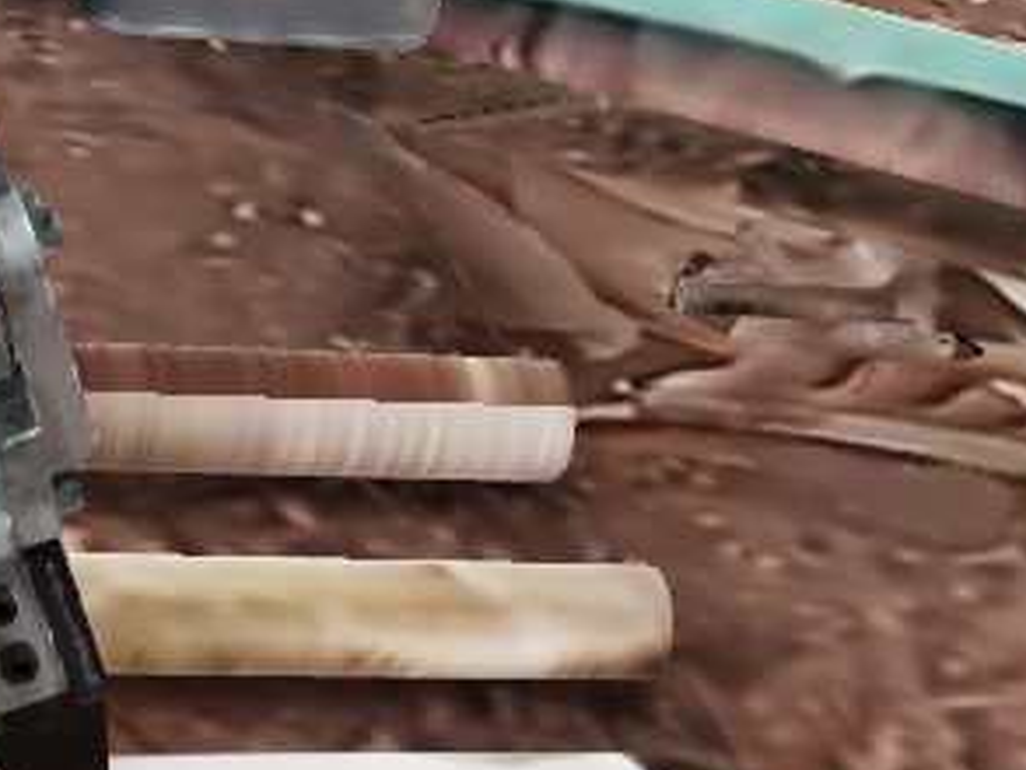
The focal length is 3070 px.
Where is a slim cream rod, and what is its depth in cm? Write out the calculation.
Location: (176, 614)
Edge pixels: (368, 674), (369, 560)
Span in the image = √((369 − 368)² + (674 − 560)²) = 114 px
True span ≈ 1.8 cm
Distance from the camera = focal length × true span / span in the image = 3070 × 1.8 / 114 = 48.5 cm
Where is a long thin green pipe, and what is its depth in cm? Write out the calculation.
Location: (737, 29)
Edge pixels: (830, 157), (869, 10)
Span in the image = √((869 − 830)² + (157 − 10)²) = 152 px
True span ≈ 3.1 cm
Distance from the camera = focal length × true span / span in the image = 3070 × 3.1 / 152 = 62.6 cm
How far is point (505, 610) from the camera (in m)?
0.479
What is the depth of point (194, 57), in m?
0.675
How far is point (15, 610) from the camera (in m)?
0.382
